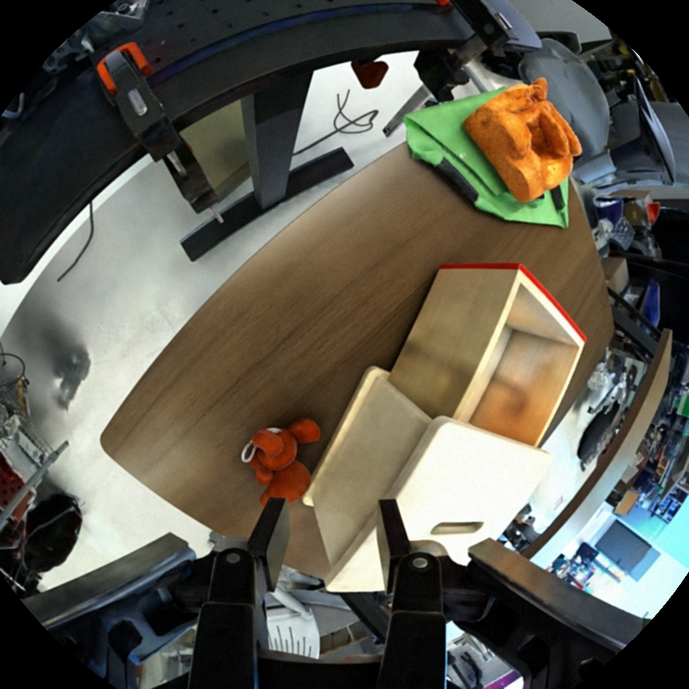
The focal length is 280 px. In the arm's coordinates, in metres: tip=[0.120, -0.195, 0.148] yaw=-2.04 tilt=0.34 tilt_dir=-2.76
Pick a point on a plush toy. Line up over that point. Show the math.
Plush toy: pixel (285, 480)
Spot straight below the gripper: (297, 398)
Error right in the image ≈ -0.018 m
Error up in the image ≈ -0.055 m
Image right, in the arm's axes = (cos(yaw), sin(yaw)) = (cos(-2.04), sin(-2.04)) = (-0.452, -0.892)
Image up, in the arm's axes = (-sin(yaw), cos(yaw)) = (0.892, -0.452)
Move = error right · image right + error up · image up = -0.018 · (-0.452, -0.892) + (-0.055) · (0.892, -0.452) = (-0.041, 0.041) m
New position = tip + move = (0.120, -0.195) + (-0.041, 0.041) = (0.079, -0.154) m
Distance to move = √((-0.041)² + 0.041²) = 0.058 m
Lined up before moving (within 0.02 m)? 0.058 ≥ 0.02, so no
